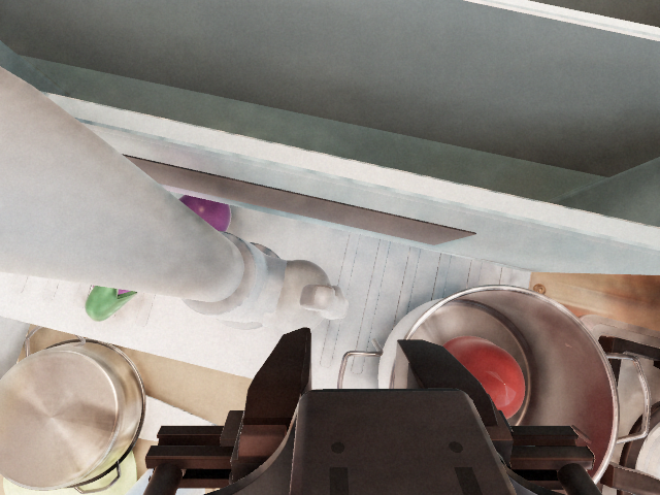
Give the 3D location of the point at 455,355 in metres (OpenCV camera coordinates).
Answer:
(0.062, 0.054, 0.210)

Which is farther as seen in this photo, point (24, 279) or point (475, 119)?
point (24, 279)

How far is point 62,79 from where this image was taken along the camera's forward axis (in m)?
0.177

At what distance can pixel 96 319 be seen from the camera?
224mm

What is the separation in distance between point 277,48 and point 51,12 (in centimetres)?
7.2

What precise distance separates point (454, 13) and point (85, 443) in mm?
312

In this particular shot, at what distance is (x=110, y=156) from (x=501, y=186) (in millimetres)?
157

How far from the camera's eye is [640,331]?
0.230m

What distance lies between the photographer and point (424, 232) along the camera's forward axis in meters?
0.139

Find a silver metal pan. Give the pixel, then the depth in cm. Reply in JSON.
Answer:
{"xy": [86, 398], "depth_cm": 27.7}

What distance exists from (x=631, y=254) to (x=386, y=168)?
0.218 feet

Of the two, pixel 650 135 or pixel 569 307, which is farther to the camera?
pixel 569 307

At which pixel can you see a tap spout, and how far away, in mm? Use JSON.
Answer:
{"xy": [46, 153], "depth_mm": 51}

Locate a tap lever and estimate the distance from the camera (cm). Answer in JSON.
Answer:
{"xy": [318, 302], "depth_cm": 14.1}

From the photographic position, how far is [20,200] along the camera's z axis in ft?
0.160

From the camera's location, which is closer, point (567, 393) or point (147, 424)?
point (567, 393)

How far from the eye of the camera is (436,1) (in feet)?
0.298

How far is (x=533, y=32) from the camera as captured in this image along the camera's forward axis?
93mm

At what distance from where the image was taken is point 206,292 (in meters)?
0.138

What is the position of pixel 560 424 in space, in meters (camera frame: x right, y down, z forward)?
(0.110, 0.084, 0.201)
